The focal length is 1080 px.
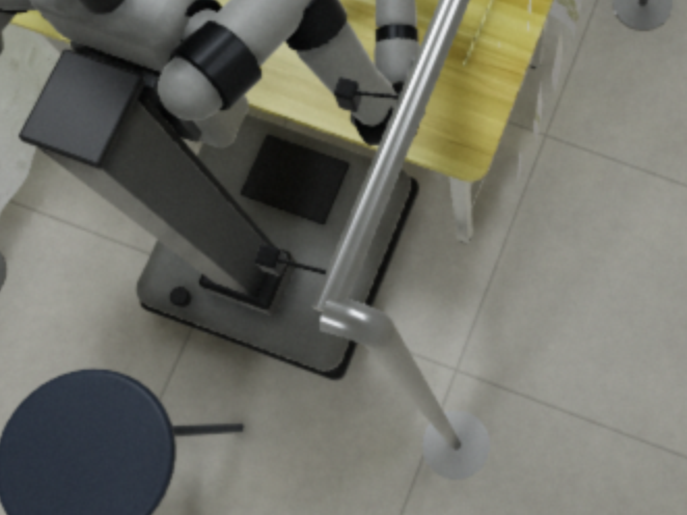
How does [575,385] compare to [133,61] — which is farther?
[575,385]

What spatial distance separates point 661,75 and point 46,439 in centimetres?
157.9

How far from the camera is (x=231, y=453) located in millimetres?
2498

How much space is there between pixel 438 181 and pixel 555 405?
590mm

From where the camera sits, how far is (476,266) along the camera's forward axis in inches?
98.88

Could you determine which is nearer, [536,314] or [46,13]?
[46,13]

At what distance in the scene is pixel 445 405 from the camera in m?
2.456

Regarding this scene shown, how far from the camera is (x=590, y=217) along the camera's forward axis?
250.0 cm

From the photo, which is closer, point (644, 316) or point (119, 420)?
point (119, 420)

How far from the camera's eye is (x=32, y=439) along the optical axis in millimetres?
2086

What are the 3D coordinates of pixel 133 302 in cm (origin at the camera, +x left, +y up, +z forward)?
(47.2, -9.8, 259.9)

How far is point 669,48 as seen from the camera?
2.560 meters

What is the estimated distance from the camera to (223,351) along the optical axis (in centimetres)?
254.8

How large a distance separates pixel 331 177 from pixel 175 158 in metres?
0.833

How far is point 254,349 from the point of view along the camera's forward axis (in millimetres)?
2445

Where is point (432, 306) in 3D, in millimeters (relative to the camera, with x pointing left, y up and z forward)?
(-208, -112, 2506)

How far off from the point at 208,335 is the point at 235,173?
0.390 metres

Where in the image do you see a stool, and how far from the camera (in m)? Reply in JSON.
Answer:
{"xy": [86, 468], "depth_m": 2.062}
